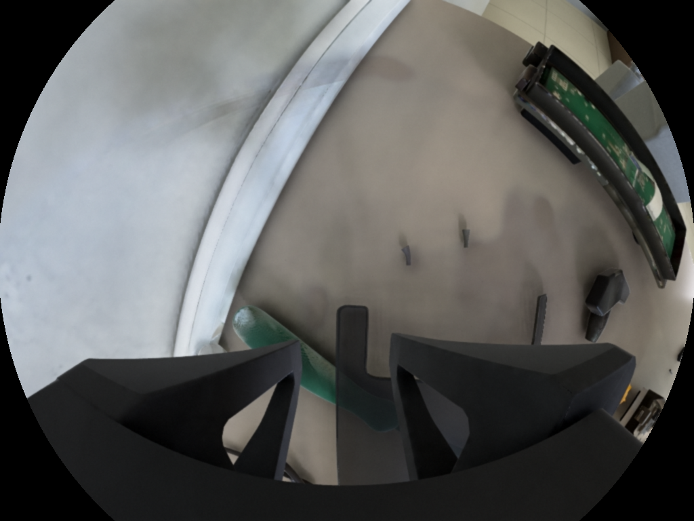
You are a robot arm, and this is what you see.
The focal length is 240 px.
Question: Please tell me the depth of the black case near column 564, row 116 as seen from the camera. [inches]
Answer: From the look of it, the black case near column 564, row 116 is 2.7in from the camera.

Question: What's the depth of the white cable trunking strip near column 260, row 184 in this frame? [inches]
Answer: The distance between the lens and the white cable trunking strip near column 260, row 184 is 4.6in.

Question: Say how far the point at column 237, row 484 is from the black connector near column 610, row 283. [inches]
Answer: A straight line from the point at column 237, row 484 to the black connector near column 610, row 283 would be 7.1in long.

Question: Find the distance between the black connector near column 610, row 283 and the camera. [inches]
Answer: In camera coordinates, the black connector near column 610, row 283 has a depth of 3.1in.

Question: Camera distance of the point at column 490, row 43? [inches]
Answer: The camera sees the point at column 490, row 43 at a depth of 3.8in.

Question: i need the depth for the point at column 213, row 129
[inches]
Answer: The camera sees the point at column 213, row 129 at a depth of 4.0in.

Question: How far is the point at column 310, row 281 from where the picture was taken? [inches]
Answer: The distance between the camera and the point at column 310, row 281 comes out to 5.1in.

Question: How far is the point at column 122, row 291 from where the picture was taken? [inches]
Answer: In this image, the depth of the point at column 122, row 291 is roughly 3.4in.

